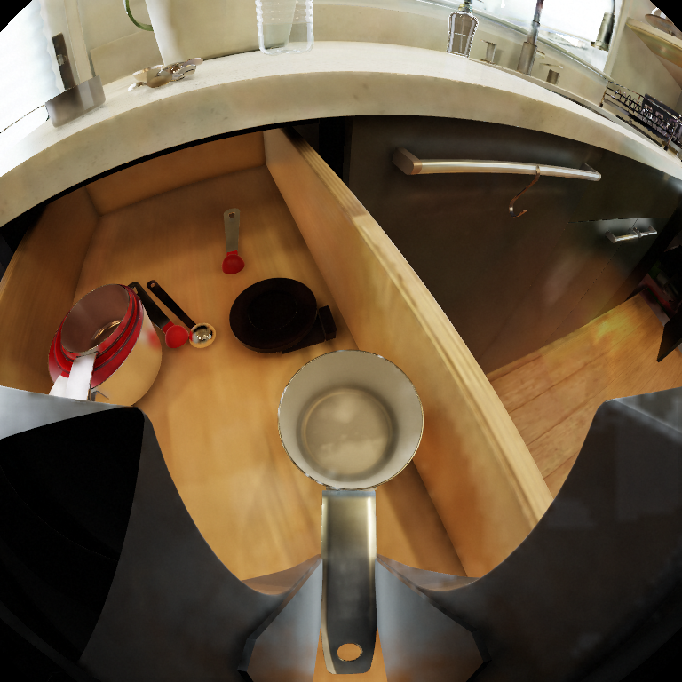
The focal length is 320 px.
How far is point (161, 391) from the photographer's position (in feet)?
0.63

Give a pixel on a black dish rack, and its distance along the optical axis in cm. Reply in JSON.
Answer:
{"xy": [612, 105], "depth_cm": 63.0}

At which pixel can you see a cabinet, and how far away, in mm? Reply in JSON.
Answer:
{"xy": [522, 327], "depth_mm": 744}

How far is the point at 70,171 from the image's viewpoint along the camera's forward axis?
0.13 metres

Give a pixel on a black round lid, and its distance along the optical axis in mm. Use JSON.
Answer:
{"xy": [257, 313], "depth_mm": 217}

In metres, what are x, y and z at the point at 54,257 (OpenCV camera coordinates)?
(-0.270, -0.078, 0.205)

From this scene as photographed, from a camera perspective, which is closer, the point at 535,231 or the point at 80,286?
the point at 80,286

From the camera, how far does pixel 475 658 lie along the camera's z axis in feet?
0.06

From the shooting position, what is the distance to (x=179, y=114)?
144 mm

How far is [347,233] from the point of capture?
17.1 centimetres

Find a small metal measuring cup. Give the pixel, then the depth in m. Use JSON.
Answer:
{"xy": [357, 448], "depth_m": 0.137}

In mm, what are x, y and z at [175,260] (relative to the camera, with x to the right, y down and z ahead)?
(-155, -75, 263)

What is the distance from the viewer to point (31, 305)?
164 millimetres

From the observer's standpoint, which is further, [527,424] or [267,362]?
[527,424]

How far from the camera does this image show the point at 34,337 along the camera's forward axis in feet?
0.54

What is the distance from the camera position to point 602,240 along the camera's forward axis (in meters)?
0.53

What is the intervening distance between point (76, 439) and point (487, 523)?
0.14 m

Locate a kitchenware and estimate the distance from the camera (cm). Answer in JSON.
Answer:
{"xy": [145, 357], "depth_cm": 17.3}

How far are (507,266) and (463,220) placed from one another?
179 millimetres

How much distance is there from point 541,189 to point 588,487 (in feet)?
1.51

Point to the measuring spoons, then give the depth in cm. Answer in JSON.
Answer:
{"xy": [145, 75], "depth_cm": 19.3}

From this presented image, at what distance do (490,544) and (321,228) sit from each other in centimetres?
21.5

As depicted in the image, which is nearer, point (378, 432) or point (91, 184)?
point (378, 432)
